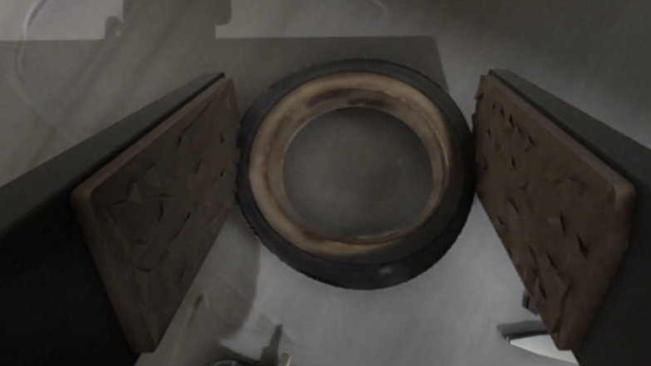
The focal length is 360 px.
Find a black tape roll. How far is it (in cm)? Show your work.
Location: (292, 92)
Edge pixels: (236, 171), (477, 176)
Span in the image = sqrt((477 - 236)^2 + (176 - 171)^2) = 241 px
Actual span: about 5.1 cm
Distance from the camera = focal length * actual span / span in the image = 360 * 5.1 / 241 = 7.6 cm
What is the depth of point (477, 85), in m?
0.113
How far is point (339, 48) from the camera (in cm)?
11.5
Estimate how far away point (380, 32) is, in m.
0.116
